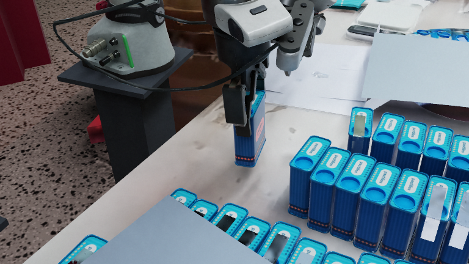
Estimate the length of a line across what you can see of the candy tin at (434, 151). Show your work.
True size ≈ 3.4 cm
Opposite edges: (423, 149), (448, 154)
Size in the image = sqrt((448 - 423)^2 + (154 - 149)^2) = 25 px
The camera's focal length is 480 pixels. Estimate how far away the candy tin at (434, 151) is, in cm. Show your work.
Distance from the camera = focal length * true size / size in the image = 480 * 3.4 / 25 = 65.3 cm
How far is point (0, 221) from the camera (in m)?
0.724
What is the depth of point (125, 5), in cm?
56.3
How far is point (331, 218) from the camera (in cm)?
68.1
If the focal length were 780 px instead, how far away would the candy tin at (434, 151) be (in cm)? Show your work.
Distance from the camera = focal length * true size / size in the image = 780 * 3.4 / 25 = 106.1 cm
